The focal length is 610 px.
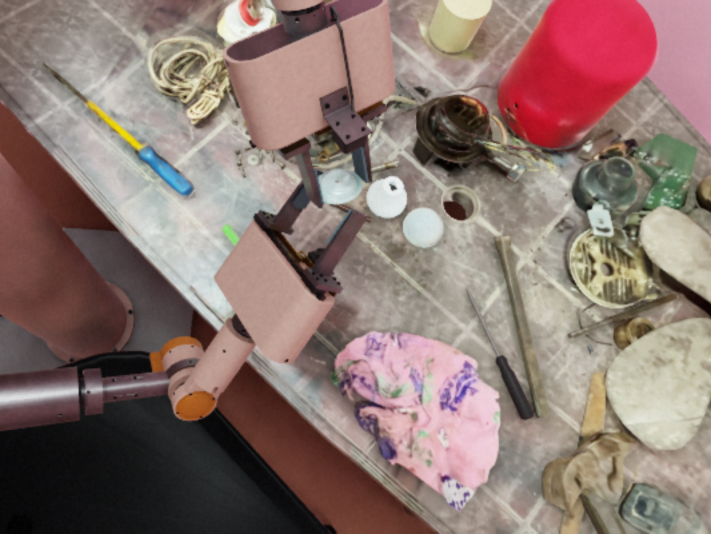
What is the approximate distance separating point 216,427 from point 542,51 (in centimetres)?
78.9

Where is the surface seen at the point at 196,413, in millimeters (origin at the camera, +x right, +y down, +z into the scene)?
(-186, 171, 701)

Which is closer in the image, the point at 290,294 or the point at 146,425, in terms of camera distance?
the point at 290,294

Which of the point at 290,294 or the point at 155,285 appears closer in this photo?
the point at 290,294

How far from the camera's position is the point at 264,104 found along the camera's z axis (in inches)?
19.17

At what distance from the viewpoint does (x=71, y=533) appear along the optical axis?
3.210 feet

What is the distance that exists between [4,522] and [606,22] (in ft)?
3.840

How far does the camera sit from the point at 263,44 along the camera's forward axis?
18.87 inches

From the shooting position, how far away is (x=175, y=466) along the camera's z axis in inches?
40.76

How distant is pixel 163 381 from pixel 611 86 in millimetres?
667

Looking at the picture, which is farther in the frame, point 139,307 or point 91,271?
point 139,307

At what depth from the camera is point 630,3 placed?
816mm

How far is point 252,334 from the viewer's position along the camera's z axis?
0.625 m

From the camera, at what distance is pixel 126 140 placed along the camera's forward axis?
2.712ft

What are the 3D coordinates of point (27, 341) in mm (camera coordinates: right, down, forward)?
(-780, 176, 1408)

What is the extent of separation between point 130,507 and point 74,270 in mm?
413

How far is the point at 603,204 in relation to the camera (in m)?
0.891
